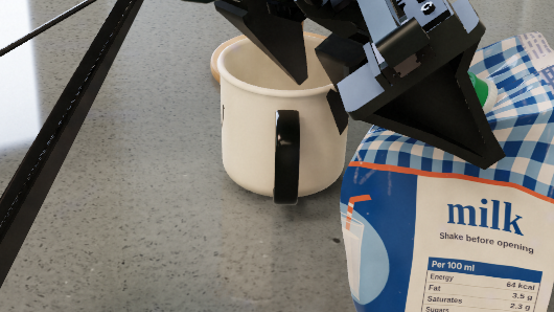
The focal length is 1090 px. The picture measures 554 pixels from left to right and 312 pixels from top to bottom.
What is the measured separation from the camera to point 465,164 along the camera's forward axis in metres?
0.510

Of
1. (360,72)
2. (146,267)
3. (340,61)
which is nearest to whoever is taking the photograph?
(360,72)

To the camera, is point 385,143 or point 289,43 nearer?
point 385,143

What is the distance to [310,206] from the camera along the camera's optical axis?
0.756m

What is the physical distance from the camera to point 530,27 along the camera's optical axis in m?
1.039

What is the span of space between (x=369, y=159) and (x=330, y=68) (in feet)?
0.511

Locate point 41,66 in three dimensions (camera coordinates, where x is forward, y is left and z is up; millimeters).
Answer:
(937, 203, 77)

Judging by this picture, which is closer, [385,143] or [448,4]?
[448,4]

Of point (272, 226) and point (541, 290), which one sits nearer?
point (541, 290)

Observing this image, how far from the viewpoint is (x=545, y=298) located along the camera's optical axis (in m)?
0.521

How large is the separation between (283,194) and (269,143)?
0.041m

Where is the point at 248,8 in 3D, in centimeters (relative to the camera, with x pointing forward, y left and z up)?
(68.5, 1.8, 9.3)

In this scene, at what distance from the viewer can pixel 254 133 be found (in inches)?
28.90

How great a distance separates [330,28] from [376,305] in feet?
0.452

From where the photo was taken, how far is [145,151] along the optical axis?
2.677 ft

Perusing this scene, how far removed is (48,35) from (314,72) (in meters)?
0.311

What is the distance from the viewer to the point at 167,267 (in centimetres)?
69.0

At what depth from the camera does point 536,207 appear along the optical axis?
503mm

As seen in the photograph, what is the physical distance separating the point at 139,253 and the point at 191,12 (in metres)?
0.402

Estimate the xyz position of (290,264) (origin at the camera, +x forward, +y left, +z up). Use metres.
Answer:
(0.697, -0.008, -0.069)

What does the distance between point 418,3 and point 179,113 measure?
47.9 cm

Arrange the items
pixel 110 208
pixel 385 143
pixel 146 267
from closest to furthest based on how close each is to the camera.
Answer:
pixel 385 143 < pixel 146 267 < pixel 110 208

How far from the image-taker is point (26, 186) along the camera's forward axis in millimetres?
306
